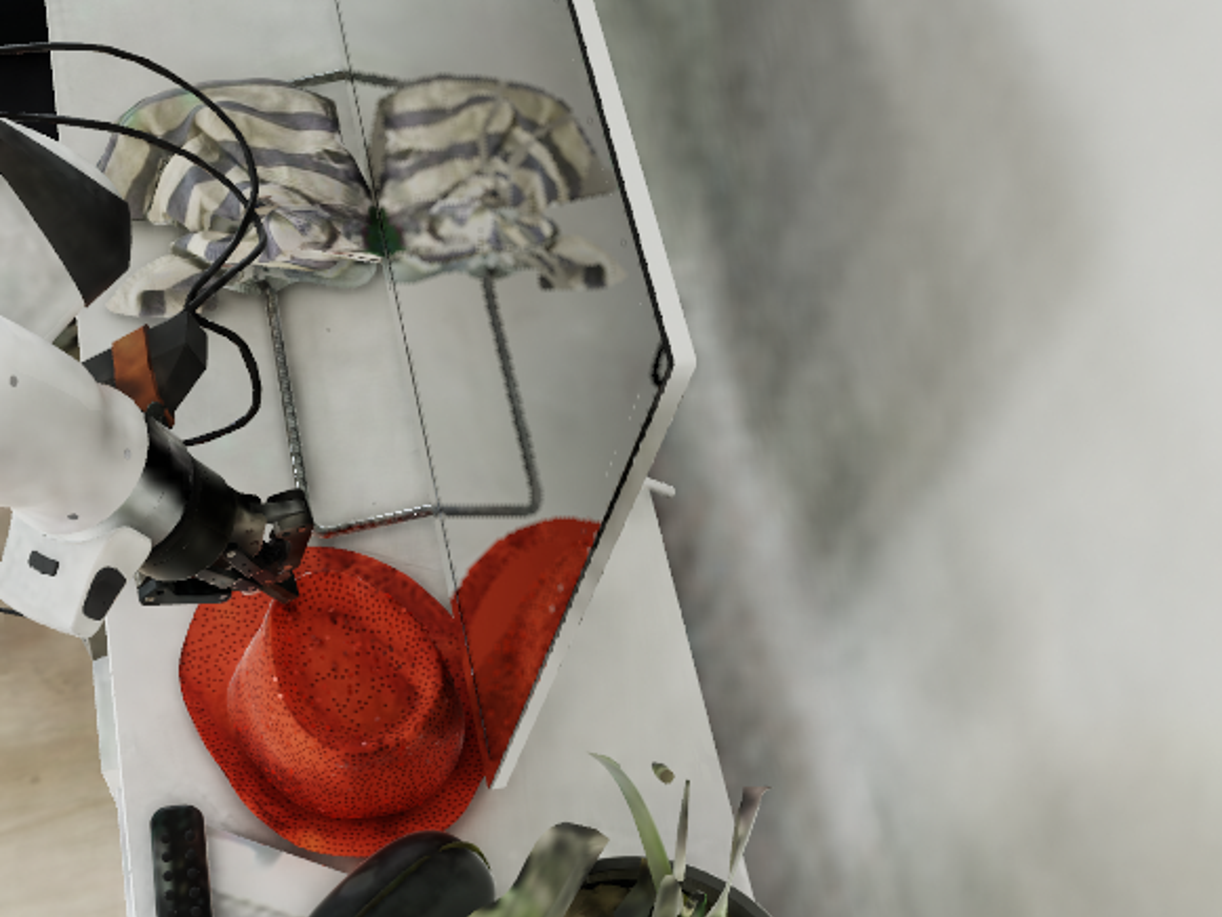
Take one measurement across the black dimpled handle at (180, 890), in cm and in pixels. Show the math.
Physical size ≈ 3.8 cm
Opposite edges: (153, 892), (210, 888)
Size in pixels = √((210 − 153)² + (892 − 888)²) = 57 px
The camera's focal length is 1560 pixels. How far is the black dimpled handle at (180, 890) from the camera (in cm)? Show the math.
Distance from the camera = focal length × physical size / size in pixels = 1560 × 3.8 / 57 = 104.0 cm
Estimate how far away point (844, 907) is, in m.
1.28
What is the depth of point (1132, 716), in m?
0.83
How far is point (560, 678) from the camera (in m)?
1.25
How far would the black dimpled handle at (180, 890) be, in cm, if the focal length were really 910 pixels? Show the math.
Distance from the camera = focal length × physical size / size in pixels = 910 × 3.8 / 57 = 60.7 cm
